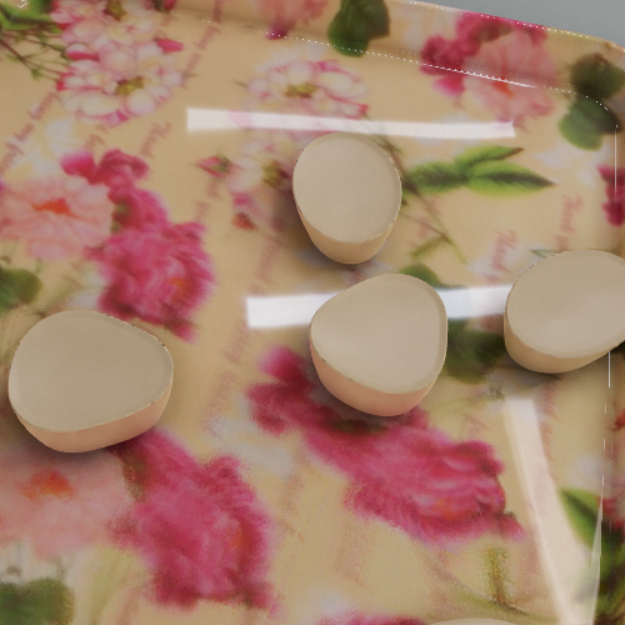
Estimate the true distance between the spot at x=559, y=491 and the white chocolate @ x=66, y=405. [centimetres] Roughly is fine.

The Euclidean distance from the spot at x=559, y=491 to the white chocolate @ x=66, y=405 measures 11 cm.

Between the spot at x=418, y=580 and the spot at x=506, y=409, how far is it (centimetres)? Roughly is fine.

A straight line from the spot at x=506, y=409 to the spot at x=418, y=580 would be 5 cm long.

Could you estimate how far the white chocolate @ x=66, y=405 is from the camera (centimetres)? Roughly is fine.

From the lens, the white chocolate @ x=66, y=405 is about 19 cm away.

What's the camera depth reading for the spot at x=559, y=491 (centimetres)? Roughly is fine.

Looking through the camera, the spot at x=559, y=491 is about 21 cm away.

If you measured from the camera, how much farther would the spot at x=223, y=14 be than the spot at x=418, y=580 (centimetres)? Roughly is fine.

From the camera, the spot at x=223, y=14 is more distant than the spot at x=418, y=580 by 11 cm.

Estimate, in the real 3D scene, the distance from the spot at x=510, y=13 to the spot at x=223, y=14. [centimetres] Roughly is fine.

The Euclidean distance from the spot at x=510, y=13 to the spot at x=223, y=14 measures 10 cm.

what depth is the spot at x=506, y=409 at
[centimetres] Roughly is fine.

The distance from the camera to the spot at x=506, y=409 comes out to 22 cm.

